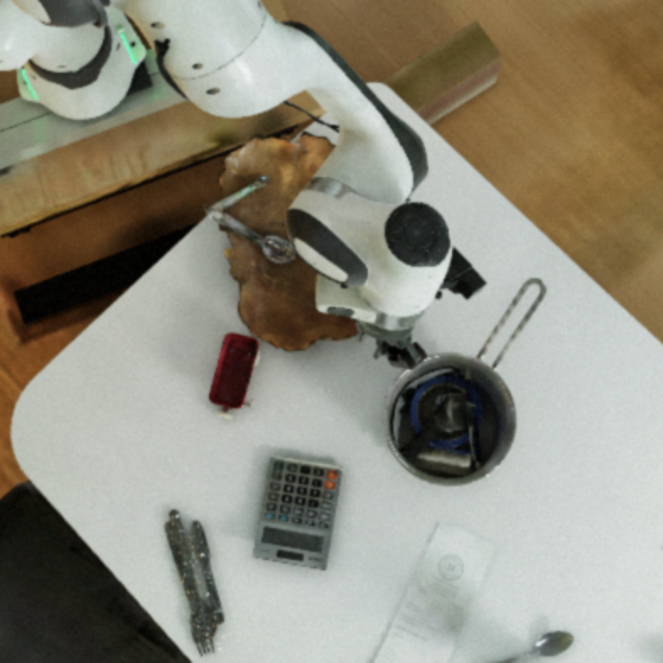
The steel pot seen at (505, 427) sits 1.68 metres from the camera.
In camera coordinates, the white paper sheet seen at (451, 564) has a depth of 1.72 metres.
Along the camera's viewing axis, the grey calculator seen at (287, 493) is 1.73 metres out.
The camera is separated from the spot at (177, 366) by 1.78 metres.
